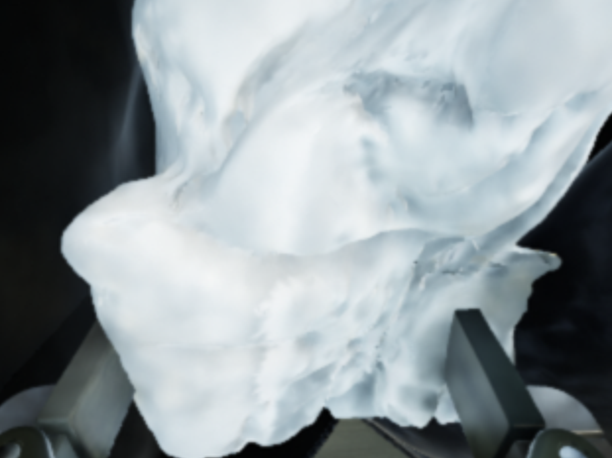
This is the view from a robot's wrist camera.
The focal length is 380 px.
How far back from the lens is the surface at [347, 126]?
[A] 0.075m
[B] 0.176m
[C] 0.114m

A

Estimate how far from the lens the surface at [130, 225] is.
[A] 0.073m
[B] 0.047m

A

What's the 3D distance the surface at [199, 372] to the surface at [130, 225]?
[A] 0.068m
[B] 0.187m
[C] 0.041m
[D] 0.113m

C

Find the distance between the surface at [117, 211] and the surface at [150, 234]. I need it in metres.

0.008m

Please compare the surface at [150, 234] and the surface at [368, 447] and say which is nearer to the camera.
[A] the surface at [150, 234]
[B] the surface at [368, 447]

A

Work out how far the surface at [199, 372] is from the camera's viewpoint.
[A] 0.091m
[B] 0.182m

A

